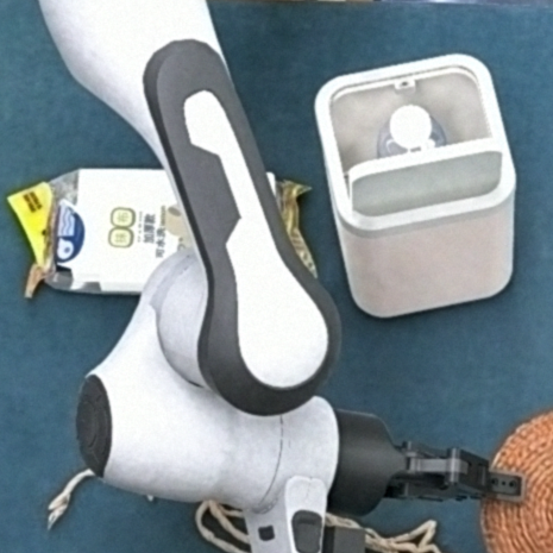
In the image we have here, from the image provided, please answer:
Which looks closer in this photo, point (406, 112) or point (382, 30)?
point (406, 112)

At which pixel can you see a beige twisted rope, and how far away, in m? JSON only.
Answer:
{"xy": [388, 546], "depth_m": 2.505}

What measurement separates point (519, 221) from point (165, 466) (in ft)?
1.704

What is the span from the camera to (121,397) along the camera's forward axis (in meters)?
2.225

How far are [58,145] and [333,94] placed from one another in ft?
0.935

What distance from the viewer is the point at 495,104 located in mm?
2499

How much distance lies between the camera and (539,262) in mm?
2621

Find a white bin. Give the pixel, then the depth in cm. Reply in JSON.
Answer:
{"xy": [456, 190], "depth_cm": 246.7}

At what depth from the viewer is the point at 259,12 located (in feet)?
9.025

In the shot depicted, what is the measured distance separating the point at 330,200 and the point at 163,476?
19.01 inches

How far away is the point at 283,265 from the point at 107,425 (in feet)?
0.564

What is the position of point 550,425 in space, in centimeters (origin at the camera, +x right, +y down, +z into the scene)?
(20.5, 11.1, 242.1)

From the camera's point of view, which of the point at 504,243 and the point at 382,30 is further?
the point at 382,30

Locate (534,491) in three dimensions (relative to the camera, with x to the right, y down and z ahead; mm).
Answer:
(192, 160, 2405)

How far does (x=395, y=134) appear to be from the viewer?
2.480 meters

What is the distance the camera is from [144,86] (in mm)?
2147

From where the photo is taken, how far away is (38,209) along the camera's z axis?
265.3 centimetres

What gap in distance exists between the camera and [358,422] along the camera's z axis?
2.316m
